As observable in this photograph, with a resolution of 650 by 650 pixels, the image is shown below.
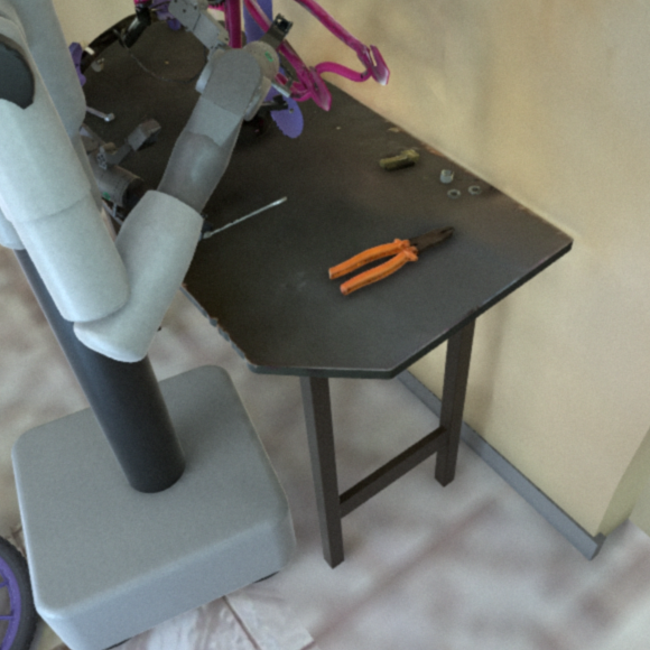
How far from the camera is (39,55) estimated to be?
764 mm

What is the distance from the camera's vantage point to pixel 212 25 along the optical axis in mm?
932

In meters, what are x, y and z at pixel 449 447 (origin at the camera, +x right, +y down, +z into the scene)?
(0.285, 0.280, 1.620)

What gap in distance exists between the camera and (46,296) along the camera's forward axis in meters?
1.067

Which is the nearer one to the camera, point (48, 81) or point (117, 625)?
point (48, 81)

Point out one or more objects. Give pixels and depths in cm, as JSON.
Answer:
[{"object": "orange handled pliers", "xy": [405, 256], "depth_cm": 110.1}]

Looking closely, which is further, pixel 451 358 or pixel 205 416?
pixel 205 416

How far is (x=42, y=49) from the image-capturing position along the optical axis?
76.2 centimetres

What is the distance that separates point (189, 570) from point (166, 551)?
0.060 m

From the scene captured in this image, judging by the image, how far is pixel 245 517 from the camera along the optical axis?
1.428 metres

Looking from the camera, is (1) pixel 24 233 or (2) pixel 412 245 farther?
(2) pixel 412 245

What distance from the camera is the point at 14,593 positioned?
5.092 ft

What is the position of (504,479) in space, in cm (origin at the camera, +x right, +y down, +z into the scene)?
(44.1, 37.8, 174.0)

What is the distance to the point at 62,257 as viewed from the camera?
28.33 inches

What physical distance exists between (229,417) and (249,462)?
132mm

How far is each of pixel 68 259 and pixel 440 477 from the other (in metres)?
1.224

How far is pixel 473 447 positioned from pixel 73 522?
0.960 metres

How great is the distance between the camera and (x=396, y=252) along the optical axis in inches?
44.15
